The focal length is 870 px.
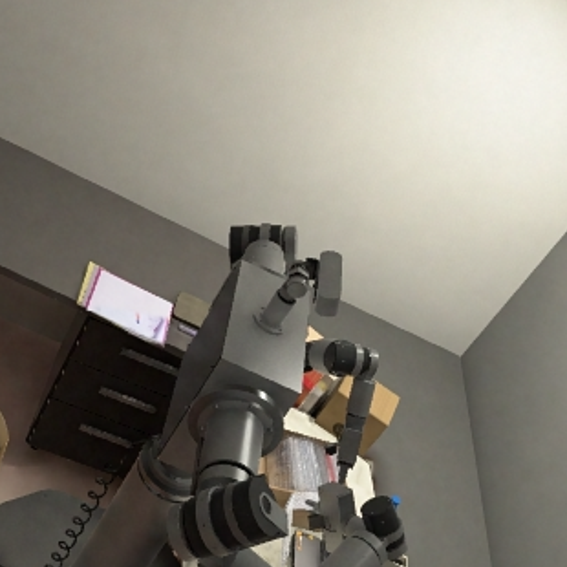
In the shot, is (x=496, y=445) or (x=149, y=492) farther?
(x=496, y=445)

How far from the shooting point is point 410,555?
2.380 metres

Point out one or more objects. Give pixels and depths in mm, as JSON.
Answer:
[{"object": "drawer", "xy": [88, 383], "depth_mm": 2656}]

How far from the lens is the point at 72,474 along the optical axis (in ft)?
9.786

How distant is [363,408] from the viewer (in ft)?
6.466

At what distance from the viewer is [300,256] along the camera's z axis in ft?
10.133

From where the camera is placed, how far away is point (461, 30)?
2584 millimetres

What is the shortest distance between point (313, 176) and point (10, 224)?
3.245 ft

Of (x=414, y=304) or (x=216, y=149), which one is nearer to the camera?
(x=216, y=149)

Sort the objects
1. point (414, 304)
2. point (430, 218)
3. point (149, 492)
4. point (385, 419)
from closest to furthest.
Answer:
point (149, 492)
point (385, 419)
point (430, 218)
point (414, 304)

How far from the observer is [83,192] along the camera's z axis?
9.432 feet

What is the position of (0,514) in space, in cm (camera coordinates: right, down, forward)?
(-74.6, 61.0, 231.0)

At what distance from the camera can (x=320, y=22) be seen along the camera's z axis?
2600 mm

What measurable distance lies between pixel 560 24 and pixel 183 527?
6.229 ft

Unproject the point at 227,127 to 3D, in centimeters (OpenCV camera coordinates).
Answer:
(-18.2, -51.0, 281.9)

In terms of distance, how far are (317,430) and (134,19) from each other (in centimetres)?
135.8

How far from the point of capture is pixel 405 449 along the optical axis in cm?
269.8

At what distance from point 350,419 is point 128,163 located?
135.7 cm
